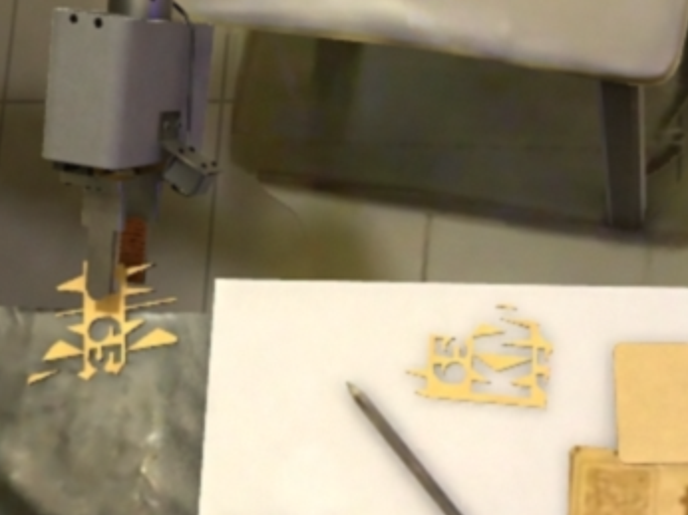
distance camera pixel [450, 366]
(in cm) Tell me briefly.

Maybe 89.3 centimeters.

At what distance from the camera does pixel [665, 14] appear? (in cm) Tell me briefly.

About 126.2 centimeters.

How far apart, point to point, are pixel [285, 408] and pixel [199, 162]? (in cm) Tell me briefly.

Estimated: 15.4 centimeters.

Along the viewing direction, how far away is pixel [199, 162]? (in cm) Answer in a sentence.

Pixel [199, 162] sits about 91.8 centimeters away.

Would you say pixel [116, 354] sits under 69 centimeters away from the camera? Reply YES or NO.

NO

